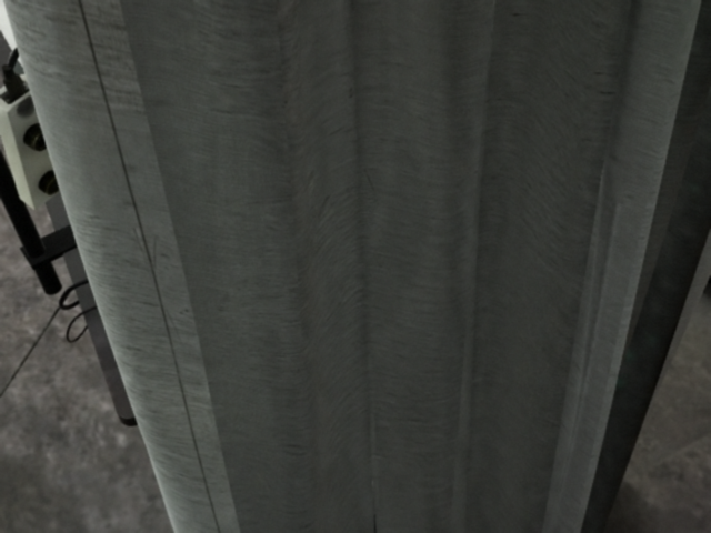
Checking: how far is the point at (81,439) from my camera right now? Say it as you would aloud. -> two hundred twenty-eight centimetres
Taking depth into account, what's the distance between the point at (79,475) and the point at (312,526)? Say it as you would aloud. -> one hundred thirty-eight centimetres
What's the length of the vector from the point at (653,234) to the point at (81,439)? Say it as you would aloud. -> one hundred seventy-four centimetres
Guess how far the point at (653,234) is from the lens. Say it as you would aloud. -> one hundred centimetres
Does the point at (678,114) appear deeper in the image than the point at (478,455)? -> no
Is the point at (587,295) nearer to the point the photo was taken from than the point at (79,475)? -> yes
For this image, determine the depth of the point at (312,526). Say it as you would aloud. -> one hundred centimetres
